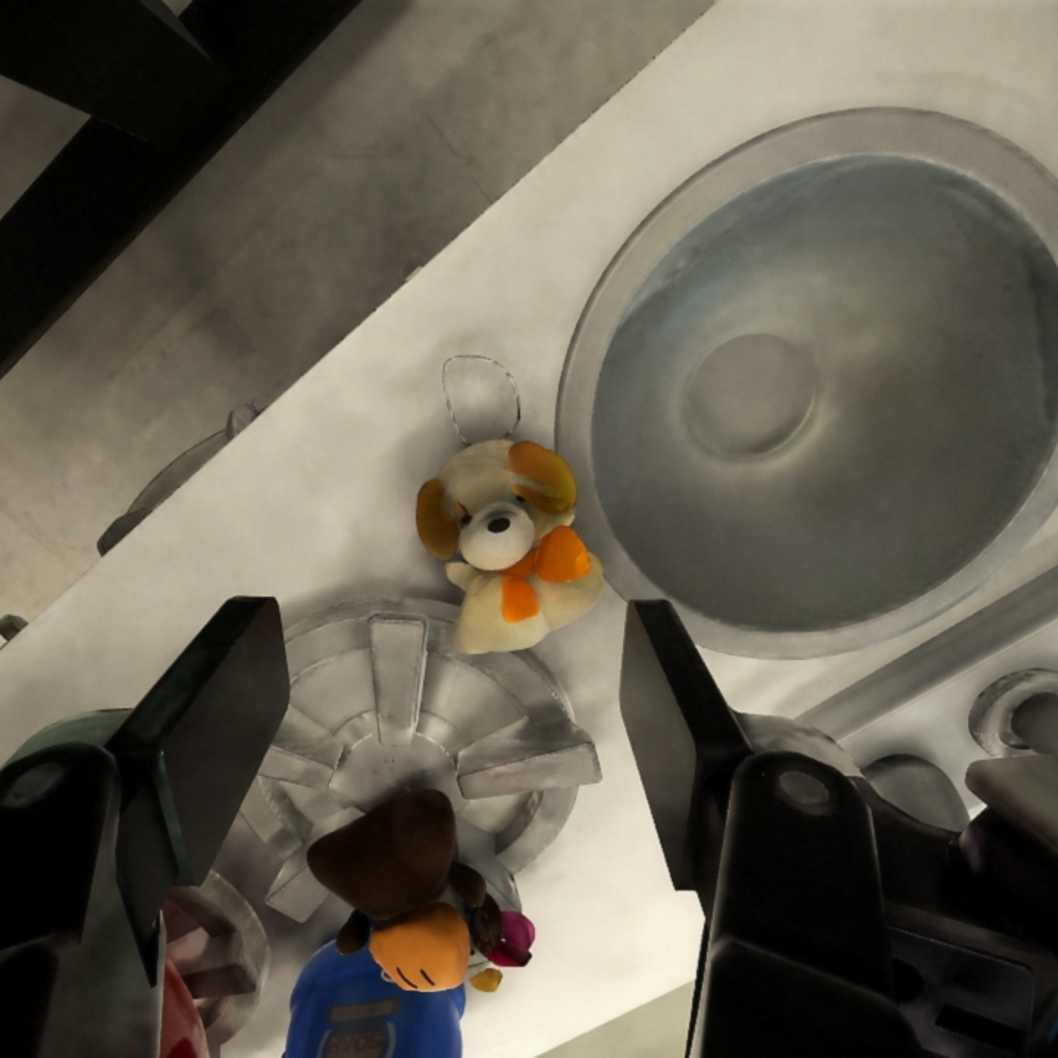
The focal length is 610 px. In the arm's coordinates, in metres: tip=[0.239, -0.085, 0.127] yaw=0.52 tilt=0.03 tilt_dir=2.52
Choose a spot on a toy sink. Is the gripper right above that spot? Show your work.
Toy sink: at (836, 448)
Where the gripper would land: (471, 502)
Offset right in the image ≈ 0.144 m
Offset up in the image ≈ -0.002 m
Image right, in the arm's axes = (cos(yaw), sin(yaw)) = (cos(0.52), sin(0.52)) = (0.868, 0.497)
Image up, in the arm's axes = (-sin(yaw), cos(yaw)) = (-0.497, 0.868)
Move = offset right · image right + offset up · image up = 0.144 · (0.868, 0.497) + (-0.002) · (-0.497, 0.868) = (0.126, 0.070) m
New position = tip + move = (0.239, -0.085) + (0.126, 0.070) = (0.365, -0.015) m
Distance to move = √(0.126² + 0.070²) = 0.144 m
Lined up (within 0.02 m)? 0.144 ≥ 0.02, so no
